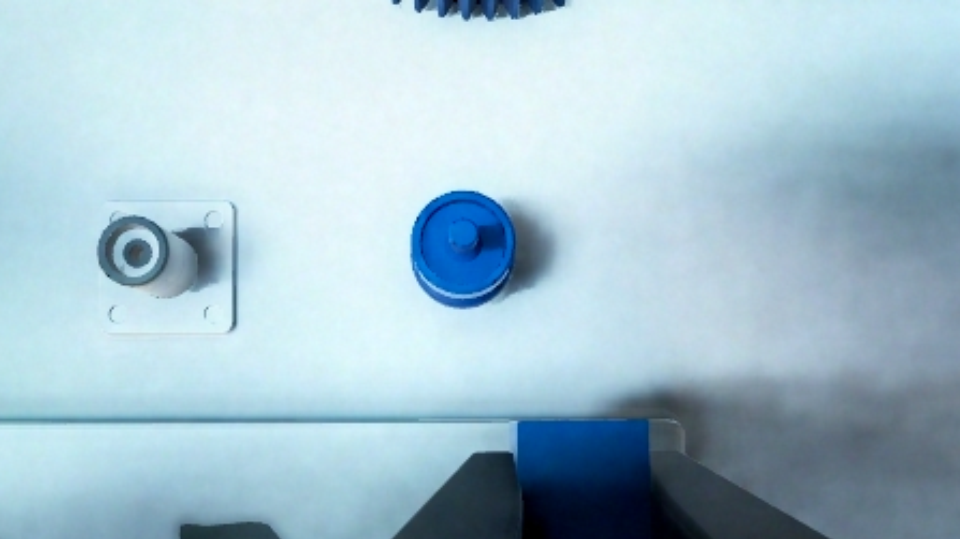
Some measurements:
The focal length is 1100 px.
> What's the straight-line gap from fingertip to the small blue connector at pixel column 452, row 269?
Around 4 centimeters
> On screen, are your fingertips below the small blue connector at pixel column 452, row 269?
Yes
